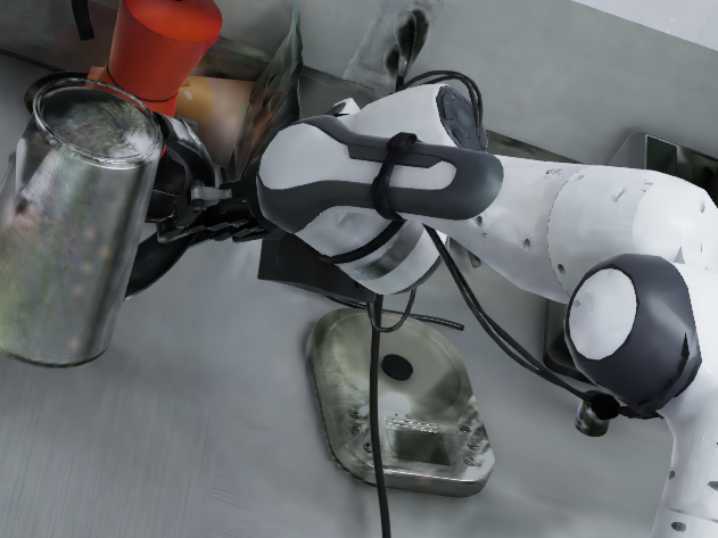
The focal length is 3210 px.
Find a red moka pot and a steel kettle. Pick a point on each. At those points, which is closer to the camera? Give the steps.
Red moka pot: pixel (141, 65), depth ≈ 314.1 cm
Steel kettle: pixel (93, 148), depth ≈ 273.8 cm
Comparison: 273.8 < 314.1
Closer: steel kettle
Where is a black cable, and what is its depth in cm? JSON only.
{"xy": [378, 452], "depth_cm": 301.7}
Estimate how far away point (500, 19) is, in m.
3.309
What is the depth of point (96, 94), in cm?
280.3
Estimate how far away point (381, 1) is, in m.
3.308
